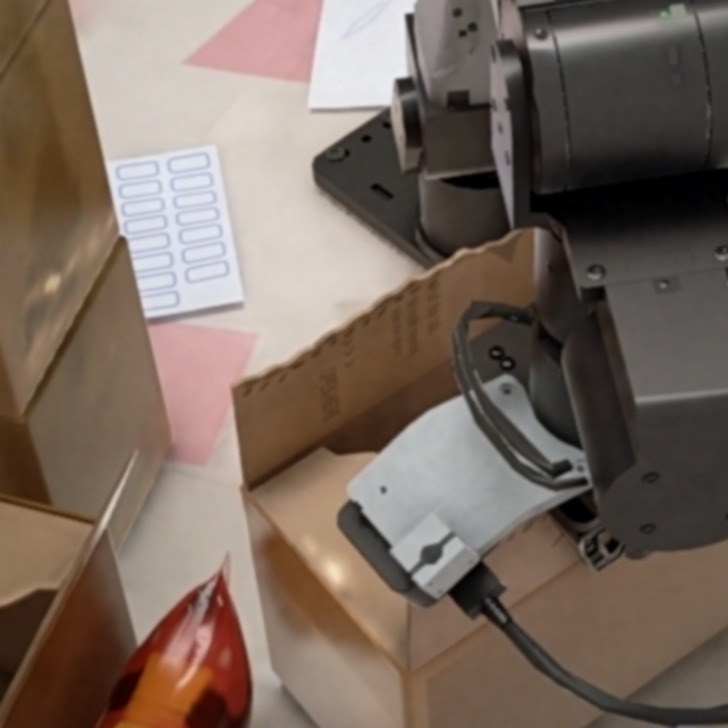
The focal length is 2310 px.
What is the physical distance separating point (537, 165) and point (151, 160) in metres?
0.588

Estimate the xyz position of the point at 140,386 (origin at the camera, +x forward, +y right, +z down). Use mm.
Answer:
(1045, -101, 10)

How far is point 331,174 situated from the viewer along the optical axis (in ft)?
3.920

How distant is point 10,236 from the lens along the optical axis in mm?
889

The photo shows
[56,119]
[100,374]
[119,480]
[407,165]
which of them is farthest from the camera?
[407,165]

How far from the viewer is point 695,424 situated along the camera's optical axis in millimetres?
645

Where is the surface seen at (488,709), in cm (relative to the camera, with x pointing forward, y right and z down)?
(90.0, 4.9, 13.5)

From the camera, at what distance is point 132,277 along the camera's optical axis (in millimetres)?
1010

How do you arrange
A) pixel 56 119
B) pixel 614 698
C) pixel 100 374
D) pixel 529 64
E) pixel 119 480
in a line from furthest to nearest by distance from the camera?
pixel 100 374 > pixel 56 119 > pixel 119 480 > pixel 614 698 > pixel 529 64

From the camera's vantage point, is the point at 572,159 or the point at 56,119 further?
the point at 56,119

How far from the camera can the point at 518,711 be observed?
0.920m

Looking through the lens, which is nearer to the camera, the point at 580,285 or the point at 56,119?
the point at 580,285

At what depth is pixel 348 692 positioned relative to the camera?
910mm

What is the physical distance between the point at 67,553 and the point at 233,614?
7.2cm

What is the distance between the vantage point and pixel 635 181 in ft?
2.272

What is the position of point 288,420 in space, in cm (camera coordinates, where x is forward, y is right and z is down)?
(88.0, -2.9, 2.1)

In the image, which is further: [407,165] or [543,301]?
[407,165]

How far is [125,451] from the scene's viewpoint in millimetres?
1045

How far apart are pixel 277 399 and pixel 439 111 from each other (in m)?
0.213

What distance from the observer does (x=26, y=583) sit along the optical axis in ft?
2.887

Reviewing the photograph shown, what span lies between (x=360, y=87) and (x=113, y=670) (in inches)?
16.76

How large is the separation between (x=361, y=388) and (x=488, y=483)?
0.459 feet

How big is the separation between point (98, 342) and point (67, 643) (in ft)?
0.513
